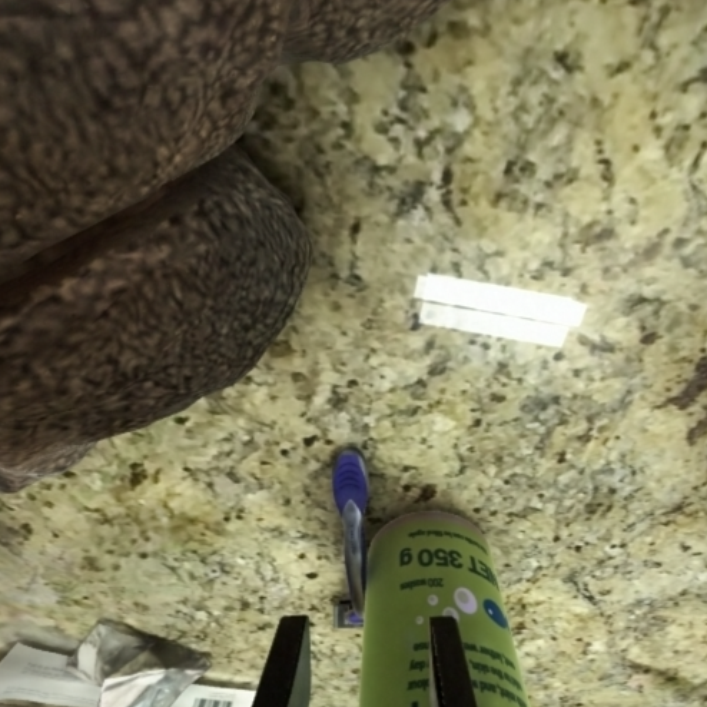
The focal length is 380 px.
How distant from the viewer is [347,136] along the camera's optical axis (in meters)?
0.13

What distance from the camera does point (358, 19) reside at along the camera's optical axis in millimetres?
75

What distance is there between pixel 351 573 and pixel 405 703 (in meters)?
0.06

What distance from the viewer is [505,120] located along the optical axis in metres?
0.12

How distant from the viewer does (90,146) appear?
0.06 m

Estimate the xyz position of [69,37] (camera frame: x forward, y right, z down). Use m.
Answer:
(0.050, -0.037, -0.042)

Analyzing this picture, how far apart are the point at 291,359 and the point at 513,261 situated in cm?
10.2

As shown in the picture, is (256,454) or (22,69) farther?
(256,454)

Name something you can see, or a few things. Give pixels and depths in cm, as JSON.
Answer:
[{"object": "razor", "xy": [347, 610], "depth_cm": 23.6}, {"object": "crumpled silver wrapper", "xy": [140, 697], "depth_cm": 27.1}]

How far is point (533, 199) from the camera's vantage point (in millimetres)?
130

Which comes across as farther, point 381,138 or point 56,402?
point 381,138

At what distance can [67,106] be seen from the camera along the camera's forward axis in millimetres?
57

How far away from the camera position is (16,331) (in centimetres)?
7.5

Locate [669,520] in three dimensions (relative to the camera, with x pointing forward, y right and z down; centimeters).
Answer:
(19.5, 16.9, 8.7)

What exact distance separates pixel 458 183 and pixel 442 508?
16.2cm

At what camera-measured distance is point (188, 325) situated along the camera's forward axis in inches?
3.65

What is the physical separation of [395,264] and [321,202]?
0.04 m

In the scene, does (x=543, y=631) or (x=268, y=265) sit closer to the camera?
(x=268, y=265)
